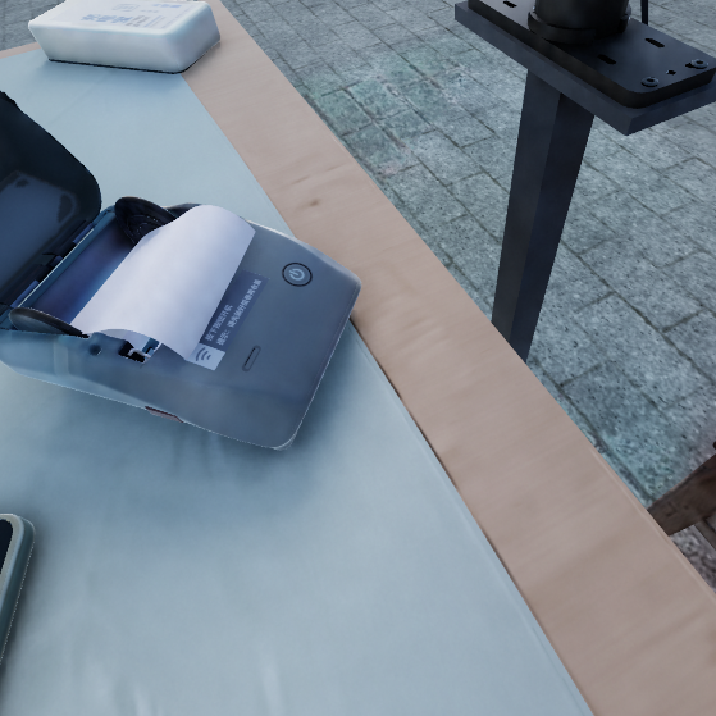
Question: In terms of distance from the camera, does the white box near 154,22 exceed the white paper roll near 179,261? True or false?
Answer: true

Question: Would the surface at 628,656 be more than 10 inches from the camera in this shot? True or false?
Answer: false

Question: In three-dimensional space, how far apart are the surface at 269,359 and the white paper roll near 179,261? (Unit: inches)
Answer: I get 1.8 inches.

